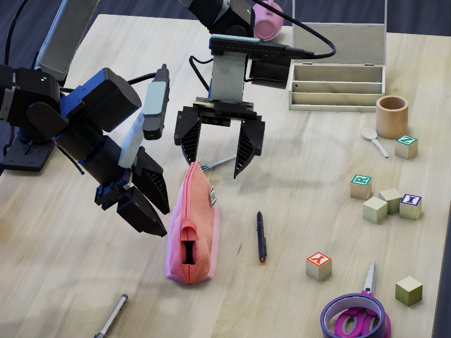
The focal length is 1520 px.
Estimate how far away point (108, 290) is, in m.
2.301
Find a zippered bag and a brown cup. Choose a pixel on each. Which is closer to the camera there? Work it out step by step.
Zippered bag: pixel (187, 247), depth ≈ 233.1 cm
Brown cup: pixel (389, 121), depth ≈ 263.1 cm
Depths: 233.1 < 263.1
Answer: zippered bag
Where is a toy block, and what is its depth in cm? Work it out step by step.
Pixel: (377, 210)
Opposite edges: (370, 221), (379, 199)
Apparent size = √((379 − 370)² + (221 − 199)²) = 24 px
True size ≈ 4.0 cm
Depth = focal length × true size / apparent size = 1520 × 4.0 / 24 = 253.3 cm
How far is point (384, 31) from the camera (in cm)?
277.4
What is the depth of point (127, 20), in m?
3.077
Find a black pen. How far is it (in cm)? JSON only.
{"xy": [260, 237], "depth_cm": 239.0}
